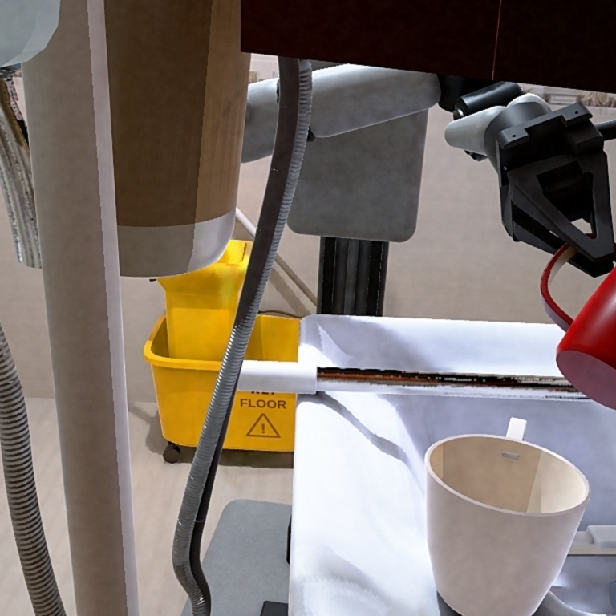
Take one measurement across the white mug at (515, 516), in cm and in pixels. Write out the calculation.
Physical span ≈ 7.9 cm
Edges: (425, 518), (582, 515)
Apparent span = √((582 − 425)² + (518 − 515)²) = 157 px
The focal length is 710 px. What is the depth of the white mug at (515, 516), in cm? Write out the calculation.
Distance = focal length × physical span ÷ apparent span = 710 × 7.9 ÷ 157 = 35.7 cm
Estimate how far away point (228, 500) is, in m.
1.727
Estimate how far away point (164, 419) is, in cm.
180.9
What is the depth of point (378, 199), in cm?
87.7
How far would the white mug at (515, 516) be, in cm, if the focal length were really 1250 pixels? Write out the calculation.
Distance = focal length × physical span ÷ apparent span = 1250 × 7.9 ÷ 157 = 62.9 cm
